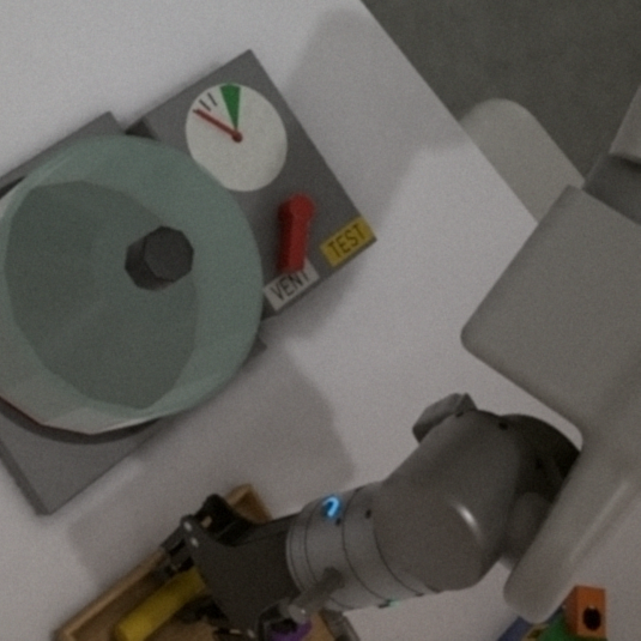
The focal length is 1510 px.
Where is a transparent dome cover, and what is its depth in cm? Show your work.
Position in the image: (143, 229)
Endpoints: (72, 143), (141, 421)
Size in pixels = √((141 − 72)² + (421 − 143)²) = 286 px
Actual size ≈ 16.0 cm
Depth = focal length × actual size / size in pixels = 1510 × 16.0 / 286 = 84.5 cm
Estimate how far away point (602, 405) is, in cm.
64.1
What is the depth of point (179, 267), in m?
0.804
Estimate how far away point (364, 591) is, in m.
0.720
